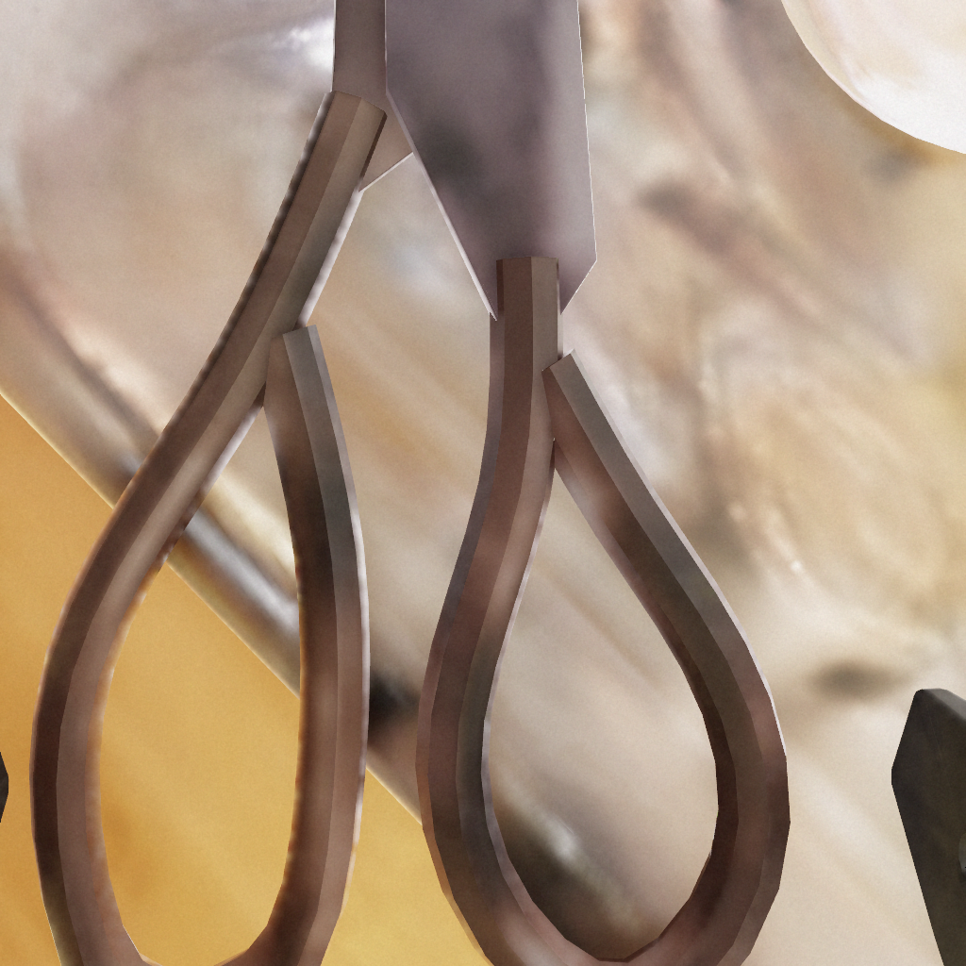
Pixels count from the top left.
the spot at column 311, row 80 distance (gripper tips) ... 4.1 in
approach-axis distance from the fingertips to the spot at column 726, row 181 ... 3.1 in
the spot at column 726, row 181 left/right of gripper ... Right
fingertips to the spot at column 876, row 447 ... 2.6 in right, 0.2 in up and 2.2 in forward
